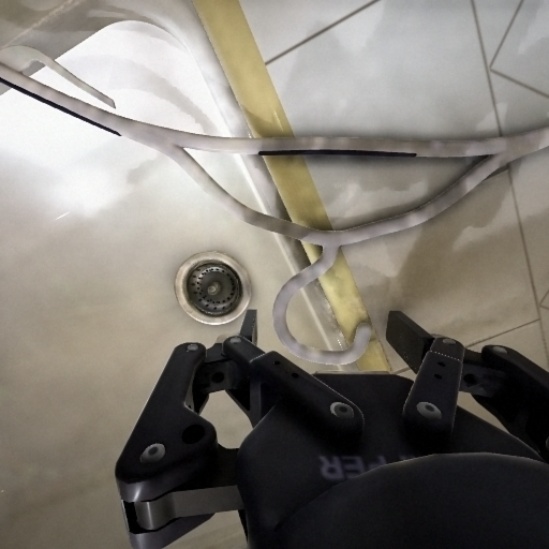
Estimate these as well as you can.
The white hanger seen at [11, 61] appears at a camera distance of 126 millimeters.
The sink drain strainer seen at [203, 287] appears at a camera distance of 375 millimeters.
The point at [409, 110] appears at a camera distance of 136 millimeters.
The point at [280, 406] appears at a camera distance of 78 millimeters.
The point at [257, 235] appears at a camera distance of 324 millimeters.
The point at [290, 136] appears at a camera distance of 140 millimeters.
